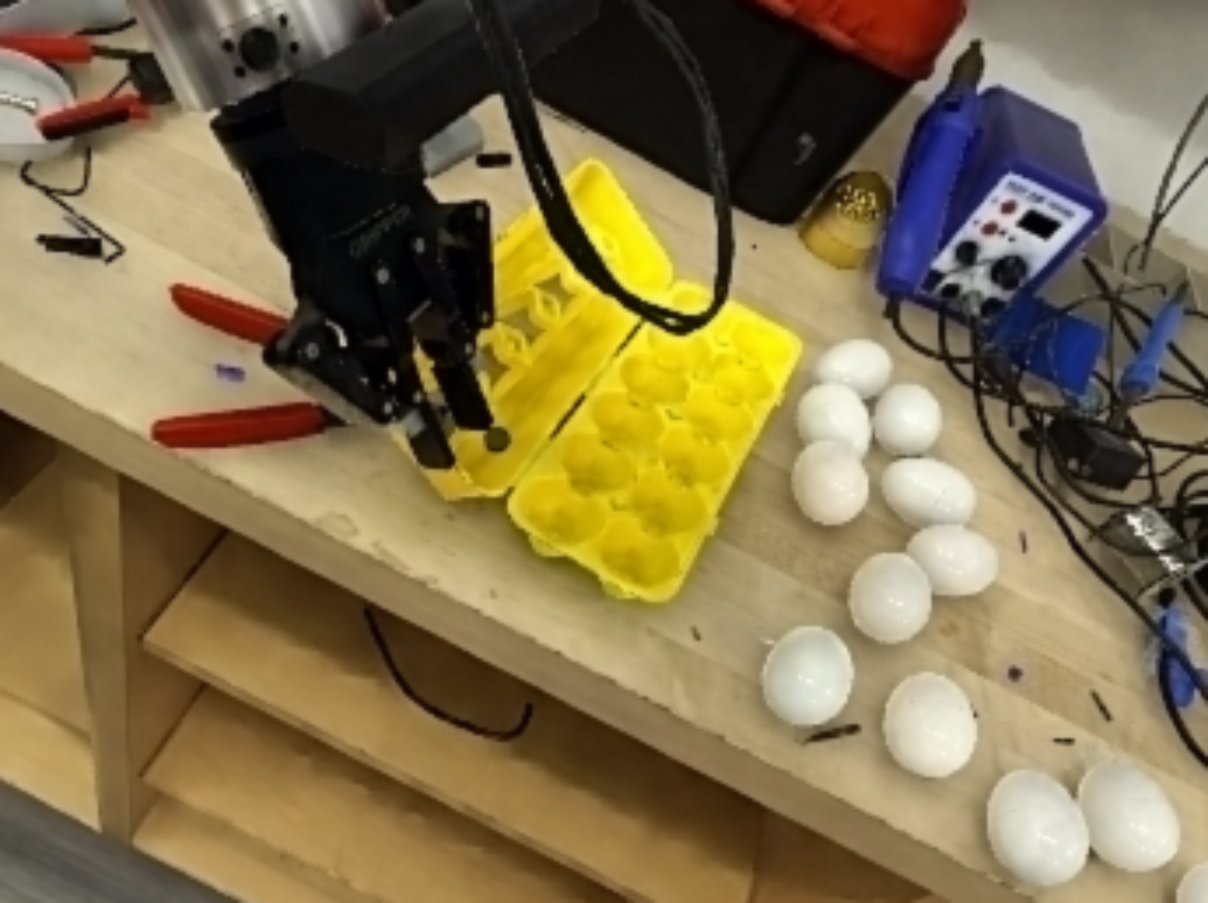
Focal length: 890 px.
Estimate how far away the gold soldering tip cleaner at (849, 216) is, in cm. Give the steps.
Real size ≈ 8.8 cm
Edge pixels: (819, 258), (881, 175)
Apparent size = √((881 − 819)² + (258 − 175)²) = 104 px
Depth = focal length × real size ÷ apparent size = 890 × 8.8 ÷ 104 = 75.3 cm
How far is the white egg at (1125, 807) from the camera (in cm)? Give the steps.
Real size ≈ 5.9 cm
Edge pixels: (1112, 763), (1145, 871)
Apparent size = √((1145 − 1112)² + (871 − 763)²) = 113 px
Depth = focal length × real size ÷ apparent size = 890 × 5.9 ÷ 113 = 46.5 cm
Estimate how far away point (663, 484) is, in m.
0.532
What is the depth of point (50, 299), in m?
0.497
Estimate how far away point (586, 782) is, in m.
0.789
